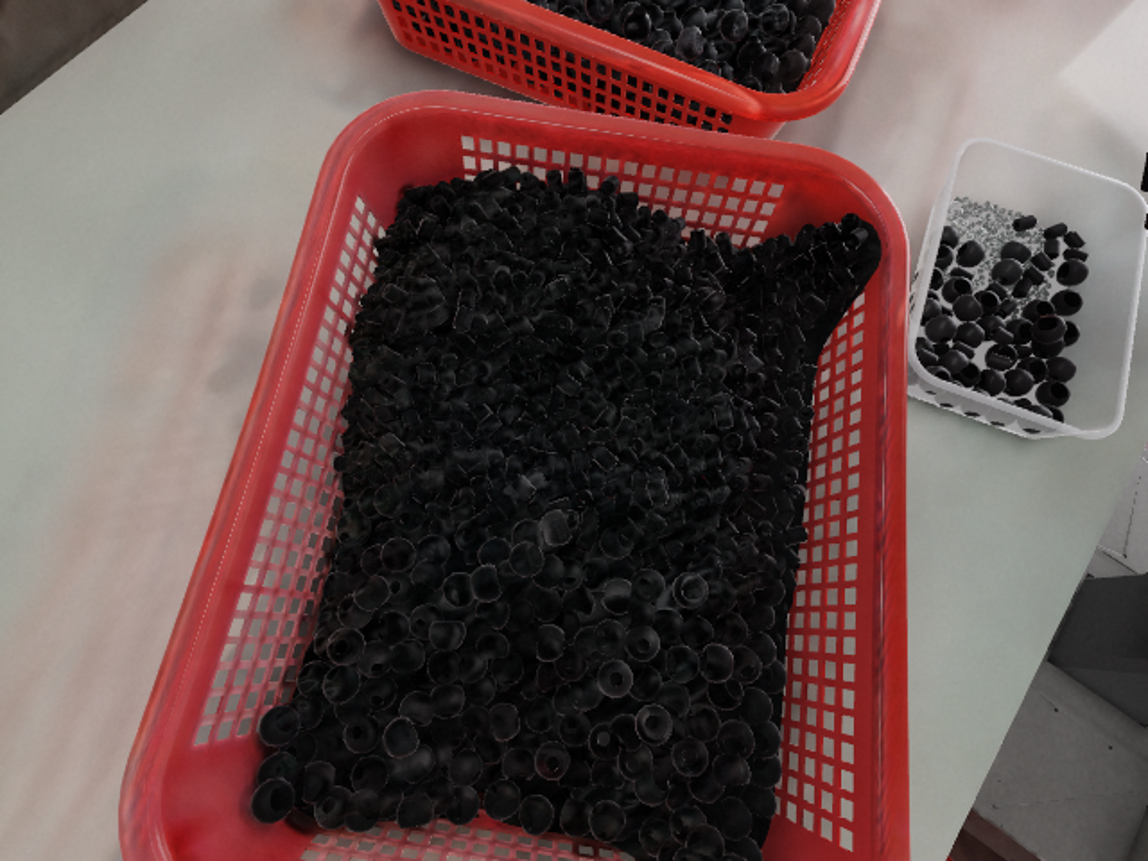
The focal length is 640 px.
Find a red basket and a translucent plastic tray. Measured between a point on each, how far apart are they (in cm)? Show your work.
Red basket: pixel (582, 38), depth: about 36.6 cm
Translucent plastic tray: pixel (1107, 318), depth: about 39.5 cm
Offset in the image plane: about 35.9 cm
Depth offset = 39.5 - 36.6 = 2.9 cm
Straight-line distance = sqrt(offset in the image plane^2 + depth offset^2) = sqrt(35.9^2 + 2.9^2) = 36.0 cm
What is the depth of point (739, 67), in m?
0.426
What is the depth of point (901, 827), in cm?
24.9
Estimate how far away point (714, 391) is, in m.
0.350
